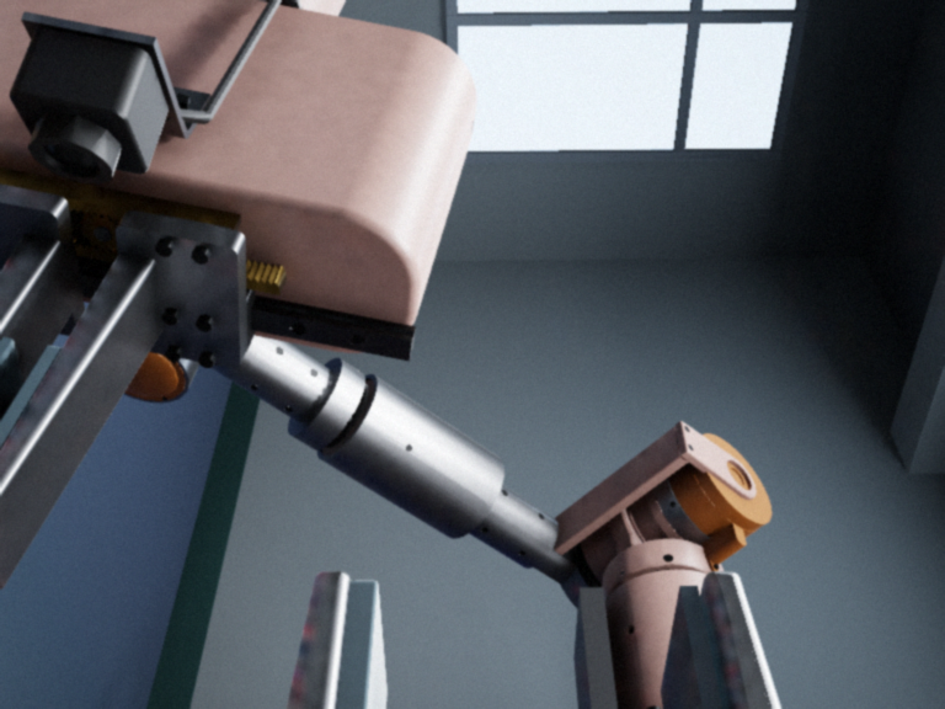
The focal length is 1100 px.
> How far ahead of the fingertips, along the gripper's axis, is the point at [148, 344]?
116 mm
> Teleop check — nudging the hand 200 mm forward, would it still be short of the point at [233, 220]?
No
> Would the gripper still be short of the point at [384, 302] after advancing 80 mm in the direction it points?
Yes
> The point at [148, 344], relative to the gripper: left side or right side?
Left
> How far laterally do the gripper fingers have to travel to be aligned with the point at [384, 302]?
27 mm to the left
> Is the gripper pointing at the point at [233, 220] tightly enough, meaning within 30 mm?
No
